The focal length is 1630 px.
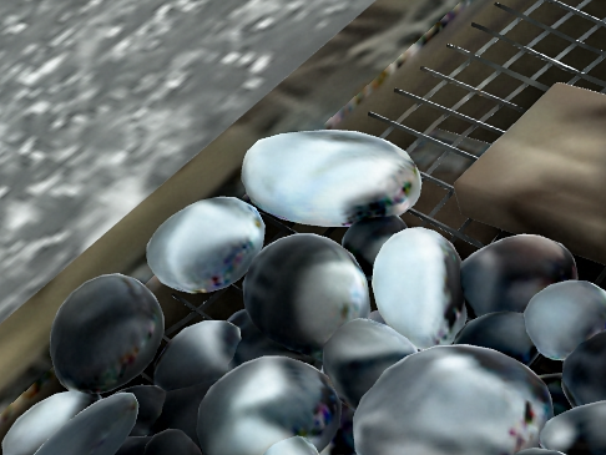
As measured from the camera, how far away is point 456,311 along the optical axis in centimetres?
28.6

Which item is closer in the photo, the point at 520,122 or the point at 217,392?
the point at 217,392

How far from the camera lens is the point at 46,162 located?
0.464 metres

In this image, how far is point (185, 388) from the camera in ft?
0.966

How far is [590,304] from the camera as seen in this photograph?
276 millimetres

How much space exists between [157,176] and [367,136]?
13.3cm

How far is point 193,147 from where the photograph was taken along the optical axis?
44.9cm

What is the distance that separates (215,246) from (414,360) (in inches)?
2.11

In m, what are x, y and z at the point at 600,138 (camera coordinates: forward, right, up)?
(0.313, 0.057, 0.017)

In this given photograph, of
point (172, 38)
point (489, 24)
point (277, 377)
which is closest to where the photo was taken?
point (277, 377)

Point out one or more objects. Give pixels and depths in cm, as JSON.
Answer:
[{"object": "dark grey pebble", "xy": [90, 435], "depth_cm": 27.8}]

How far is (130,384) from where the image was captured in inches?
12.54

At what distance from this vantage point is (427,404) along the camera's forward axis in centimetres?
26.4

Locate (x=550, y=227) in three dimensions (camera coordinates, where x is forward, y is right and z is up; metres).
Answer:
(0.302, 0.046, 0.000)

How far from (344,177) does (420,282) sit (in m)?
0.032

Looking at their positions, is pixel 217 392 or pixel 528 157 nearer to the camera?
pixel 217 392

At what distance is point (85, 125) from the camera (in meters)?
0.473

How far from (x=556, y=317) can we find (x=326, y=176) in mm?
58
